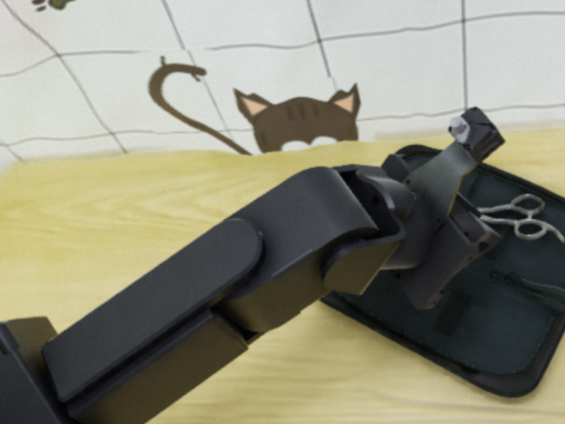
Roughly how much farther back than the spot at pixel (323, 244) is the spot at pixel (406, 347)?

167 millimetres

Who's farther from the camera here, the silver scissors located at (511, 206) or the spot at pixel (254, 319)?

The silver scissors located at (511, 206)

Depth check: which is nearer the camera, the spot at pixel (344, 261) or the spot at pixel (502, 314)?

The spot at pixel (344, 261)

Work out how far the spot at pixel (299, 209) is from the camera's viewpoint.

468 millimetres

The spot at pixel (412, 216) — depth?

506 millimetres

